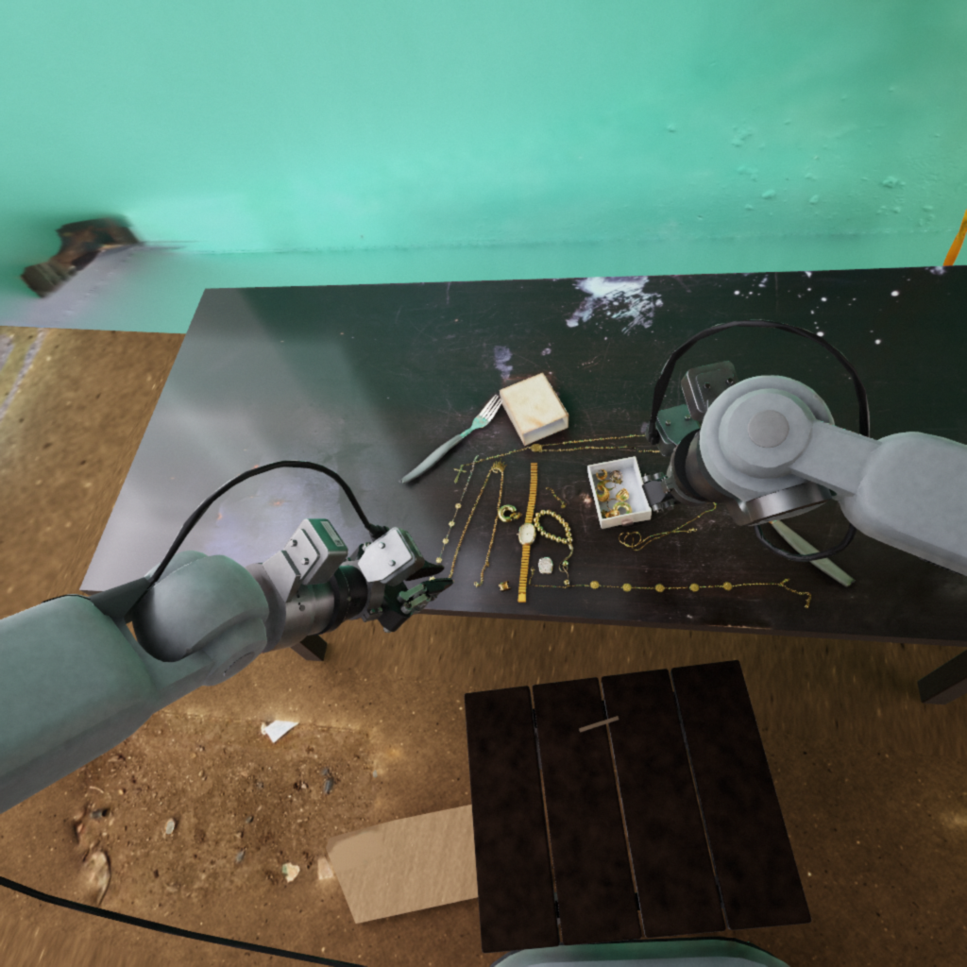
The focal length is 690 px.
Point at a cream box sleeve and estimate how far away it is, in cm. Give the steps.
Pixel: (535, 411)
Edges: (521, 381), (548, 435)
Size in the image = sqrt((548 - 521)^2 + (435 - 381)^2) = 60 px
True size: about 8.9 cm
Depth = focal length * true size / size in the image = 690 * 8.9 / 60 = 102.3 cm
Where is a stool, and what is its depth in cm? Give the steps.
Pixel: (502, 826)
Edges: (473, 819), (776, 791)
Size in the image = sqrt((776 - 473)^2 + (819 - 791)^2) = 304 px
True size: about 41.9 cm
Depth = focal length * true size / size in the image = 690 * 41.9 / 304 = 95.1 cm
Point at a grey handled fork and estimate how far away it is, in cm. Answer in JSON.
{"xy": [424, 466], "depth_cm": 97.8}
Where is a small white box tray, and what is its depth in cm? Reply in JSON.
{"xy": [633, 486], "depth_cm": 92.1}
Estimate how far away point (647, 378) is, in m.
1.010
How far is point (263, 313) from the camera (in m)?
1.194
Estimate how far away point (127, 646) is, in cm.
46.7
